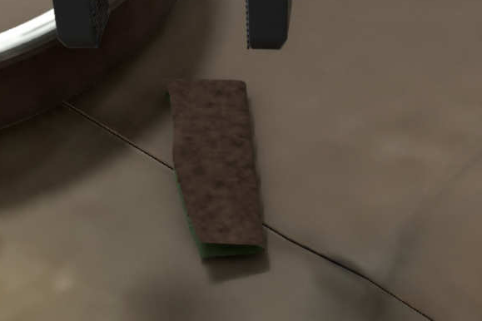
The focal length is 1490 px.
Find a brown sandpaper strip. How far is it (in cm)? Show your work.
Pixel: (216, 182)
Edges: (174, 170), (254, 161)
Apparent span = sqrt((254 - 174)^2 + (170 - 161)^2) = 81 px
Actual span: about 1.9 cm
Distance = focal length * actual span / apparent span = 1490 * 1.9 / 81 = 35.0 cm
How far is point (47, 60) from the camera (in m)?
0.358
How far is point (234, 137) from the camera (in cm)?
35.2
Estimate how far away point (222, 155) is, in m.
0.347
